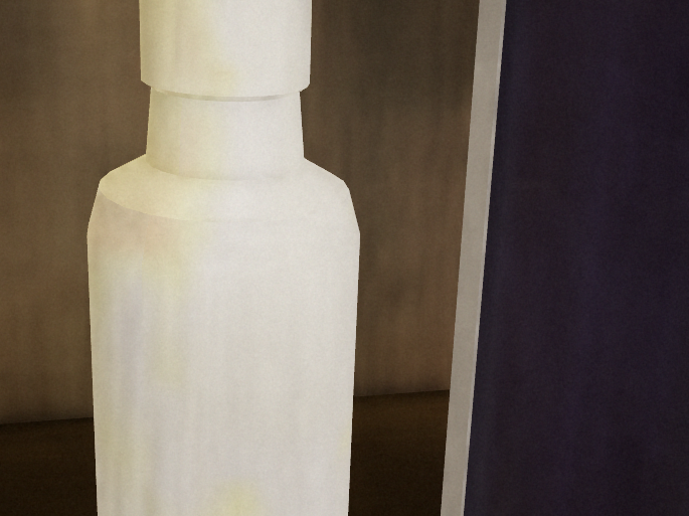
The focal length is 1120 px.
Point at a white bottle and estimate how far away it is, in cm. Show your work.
Position in the image: (206, 428)
Endpoints: (88, 263), (359, 263)
Size in pixels = 359 − 88 = 271 px
Actual size ≈ 4.0 cm
Distance from the camera = focal length × actual size ÷ size in pixels = 1120 × 4.0 ÷ 271 = 16.5 cm
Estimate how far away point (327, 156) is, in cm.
37.2
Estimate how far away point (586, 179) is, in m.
0.205
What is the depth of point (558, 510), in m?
0.223
